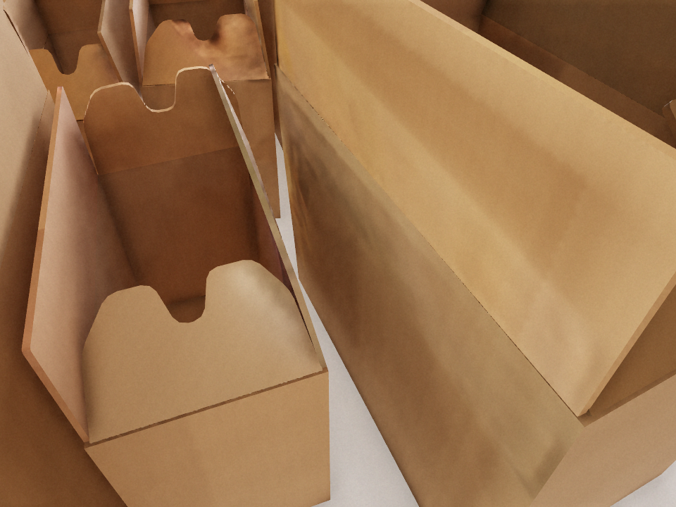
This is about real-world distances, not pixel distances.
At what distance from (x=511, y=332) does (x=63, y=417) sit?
6.59 inches

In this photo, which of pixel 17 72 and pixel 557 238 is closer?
pixel 557 238

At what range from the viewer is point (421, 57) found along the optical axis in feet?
0.474

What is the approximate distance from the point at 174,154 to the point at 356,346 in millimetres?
150

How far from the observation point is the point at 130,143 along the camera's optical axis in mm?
273

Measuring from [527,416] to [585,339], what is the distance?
4.0 centimetres

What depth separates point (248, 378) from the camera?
0.185m

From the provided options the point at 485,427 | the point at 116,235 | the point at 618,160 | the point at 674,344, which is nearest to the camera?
the point at 618,160

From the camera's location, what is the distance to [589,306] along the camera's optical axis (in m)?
0.112

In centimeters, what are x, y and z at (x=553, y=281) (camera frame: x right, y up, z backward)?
(4.9, -0.6, -12.0)

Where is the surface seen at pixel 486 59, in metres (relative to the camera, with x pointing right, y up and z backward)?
(0.034, 0.045, -0.121)

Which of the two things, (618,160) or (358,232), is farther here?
(358,232)

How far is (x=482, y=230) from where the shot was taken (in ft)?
0.461

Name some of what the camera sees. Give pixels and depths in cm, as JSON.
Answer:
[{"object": "small box", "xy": [236, 356], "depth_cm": 18.7}]

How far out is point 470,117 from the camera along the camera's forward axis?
132mm

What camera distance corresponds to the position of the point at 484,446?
0.177 m

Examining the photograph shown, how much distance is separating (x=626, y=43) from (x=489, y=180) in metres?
0.151

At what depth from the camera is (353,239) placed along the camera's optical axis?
9.40 inches
